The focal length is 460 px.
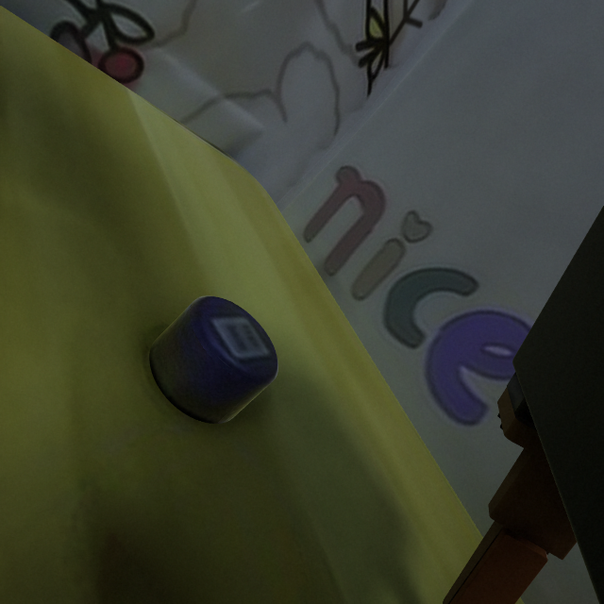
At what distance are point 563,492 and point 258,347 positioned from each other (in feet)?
0.296

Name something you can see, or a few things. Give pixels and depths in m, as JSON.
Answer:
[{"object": "small purple jar", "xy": [184, 365], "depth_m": 0.127}]

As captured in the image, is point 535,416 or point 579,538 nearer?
point 579,538

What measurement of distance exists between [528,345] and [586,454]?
6.5 cm

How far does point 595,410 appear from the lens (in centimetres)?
7.6

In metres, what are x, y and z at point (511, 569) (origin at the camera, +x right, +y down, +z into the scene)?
(0.058, 0.074, 0.127)

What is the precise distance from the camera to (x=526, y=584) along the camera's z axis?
0.414 ft

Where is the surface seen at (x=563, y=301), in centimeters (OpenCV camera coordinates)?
(6.8, 0.0, 11.9)

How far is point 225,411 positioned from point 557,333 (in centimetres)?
9.1

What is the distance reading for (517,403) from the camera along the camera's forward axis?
128 mm

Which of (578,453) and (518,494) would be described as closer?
(578,453)

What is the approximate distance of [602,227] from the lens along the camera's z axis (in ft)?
0.387

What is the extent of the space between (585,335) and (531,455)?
1.76 inches

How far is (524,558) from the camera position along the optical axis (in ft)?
0.410

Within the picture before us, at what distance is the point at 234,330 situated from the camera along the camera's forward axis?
0.139 meters

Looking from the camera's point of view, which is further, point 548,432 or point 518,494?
point 518,494

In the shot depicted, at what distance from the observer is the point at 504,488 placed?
130 millimetres

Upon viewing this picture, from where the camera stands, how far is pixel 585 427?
0.076 meters
